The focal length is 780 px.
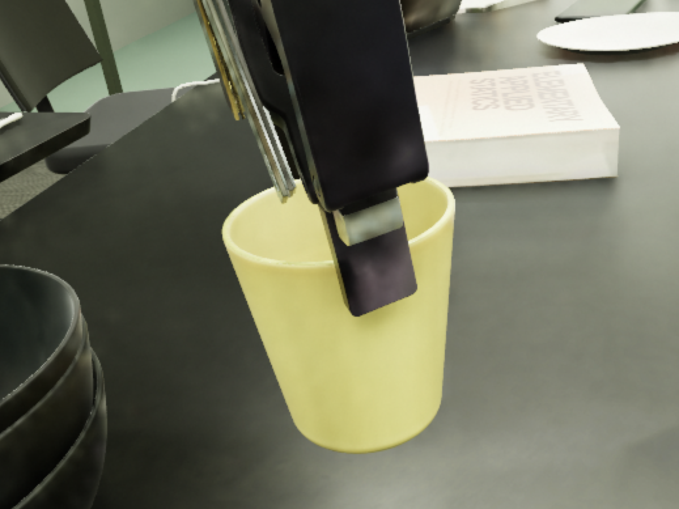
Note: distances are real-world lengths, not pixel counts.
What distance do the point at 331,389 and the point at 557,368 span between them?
178 millimetres

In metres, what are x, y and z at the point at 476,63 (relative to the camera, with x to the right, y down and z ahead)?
(0.165, -0.229, 0.939)

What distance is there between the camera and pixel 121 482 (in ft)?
1.171

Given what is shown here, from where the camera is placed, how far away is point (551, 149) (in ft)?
1.912

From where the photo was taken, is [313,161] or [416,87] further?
[416,87]

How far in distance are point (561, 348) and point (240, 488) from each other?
0.591 ft

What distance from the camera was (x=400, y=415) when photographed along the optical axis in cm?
26.4

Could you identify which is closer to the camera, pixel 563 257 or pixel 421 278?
pixel 421 278

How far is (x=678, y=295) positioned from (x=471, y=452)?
0.572 feet

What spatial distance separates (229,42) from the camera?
0.205m

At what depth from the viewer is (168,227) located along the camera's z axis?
0.612m

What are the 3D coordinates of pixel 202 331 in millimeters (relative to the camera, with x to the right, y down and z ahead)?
(-82, 46, 466)

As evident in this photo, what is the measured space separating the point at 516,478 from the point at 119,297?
29.8 cm

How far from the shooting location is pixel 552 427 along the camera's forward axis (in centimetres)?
35.2

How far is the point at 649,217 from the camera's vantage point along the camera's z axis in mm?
525

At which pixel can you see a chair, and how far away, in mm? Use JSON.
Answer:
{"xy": [42, 21], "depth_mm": 1917}

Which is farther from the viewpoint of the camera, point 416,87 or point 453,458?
point 416,87

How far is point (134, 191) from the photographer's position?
69.0cm
